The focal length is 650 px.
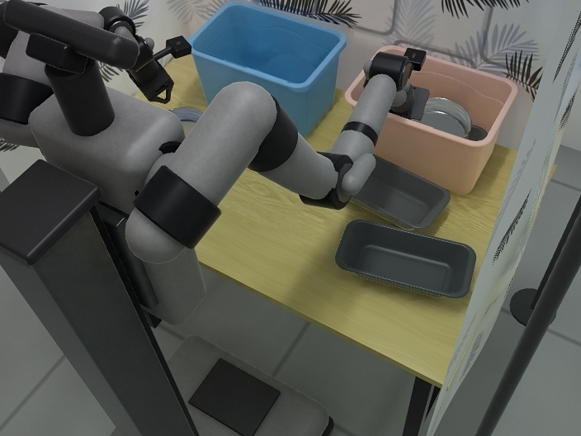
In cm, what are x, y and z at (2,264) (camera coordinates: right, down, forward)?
(-37.5, 6.1, 83.8)

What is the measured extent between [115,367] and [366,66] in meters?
0.682

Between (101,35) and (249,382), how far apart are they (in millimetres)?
1214

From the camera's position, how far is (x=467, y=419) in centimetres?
183.4

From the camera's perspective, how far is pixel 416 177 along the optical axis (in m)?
1.363

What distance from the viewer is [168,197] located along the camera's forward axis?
761 millimetres

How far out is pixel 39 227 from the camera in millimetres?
769

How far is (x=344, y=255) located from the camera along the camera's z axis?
1.255m

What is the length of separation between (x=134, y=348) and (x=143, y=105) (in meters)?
0.415

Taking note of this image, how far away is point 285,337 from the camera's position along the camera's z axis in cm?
202.7

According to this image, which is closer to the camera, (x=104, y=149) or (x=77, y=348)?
(x=104, y=149)

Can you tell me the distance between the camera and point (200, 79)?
153.8 centimetres

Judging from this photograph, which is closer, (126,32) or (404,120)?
(126,32)

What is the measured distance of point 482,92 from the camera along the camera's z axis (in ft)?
4.578

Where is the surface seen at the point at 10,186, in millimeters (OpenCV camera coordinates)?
(-355, -40, 814)

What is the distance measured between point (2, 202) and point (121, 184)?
0.146m

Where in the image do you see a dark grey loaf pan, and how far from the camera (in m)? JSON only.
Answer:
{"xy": [405, 252], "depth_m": 1.301}

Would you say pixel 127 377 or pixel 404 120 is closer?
pixel 127 377
